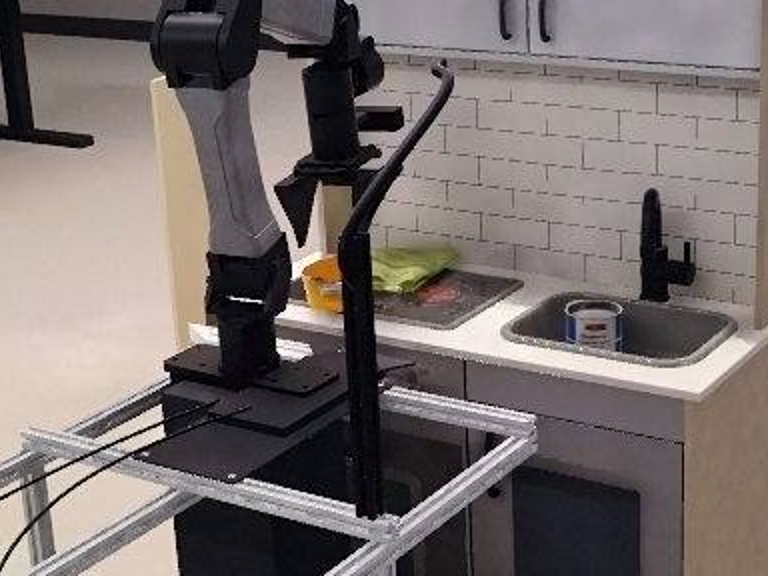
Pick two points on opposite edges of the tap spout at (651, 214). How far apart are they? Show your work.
True size: about 8.4 cm
Endpoints: (651, 188), (651, 258)
Size in the image = 258 - 188 = 70 px
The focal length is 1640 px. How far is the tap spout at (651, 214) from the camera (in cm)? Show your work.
Depth = focal length * true size / size in the image = 1640 * 8.4 / 70 = 196.8 cm
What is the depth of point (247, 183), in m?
1.706
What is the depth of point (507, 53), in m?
1.976
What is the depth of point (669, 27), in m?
1.842
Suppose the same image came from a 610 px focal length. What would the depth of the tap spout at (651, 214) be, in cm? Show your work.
Depth = focal length * true size / size in the image = 610 * 8.4 / 70 = 73.2 cm
